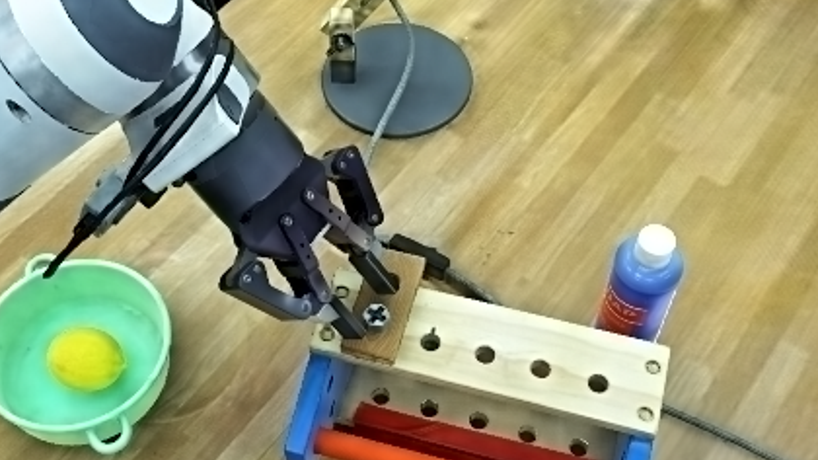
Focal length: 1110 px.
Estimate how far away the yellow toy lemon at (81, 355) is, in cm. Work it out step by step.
True size ≈ 5.5 cm
Opposite edges: (60, 334), (109, 383)
Size in the image = sqrt((109 - 60)^2 + (383 - 334)^2) = 69 px
Depth = focal length * true size / size in the image = 1110 * 5.5 / 69 = 88.5 cm
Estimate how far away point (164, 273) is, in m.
0.97
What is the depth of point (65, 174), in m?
1.04
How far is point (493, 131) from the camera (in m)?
1.06
